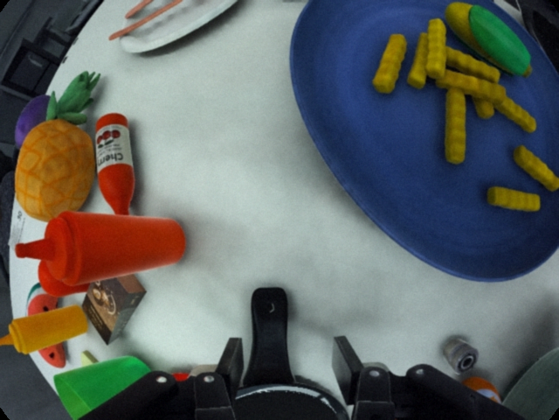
real distance the surface at (463, 291) to the small printed box at (100, 303) (meters): 0.285
the yellow toy food at (454, 110) camera range (meters): 0.110
the red ketchup bottle at (112, 241) z-depth (meters): 0.092
direct distance the small red bottle at (107, 148)–the surface at (263, 116) (meters): 0.124
d(the red ketchup bottle at (112, 241), the toy pineapple at (38, 174)) (meters): 0.134
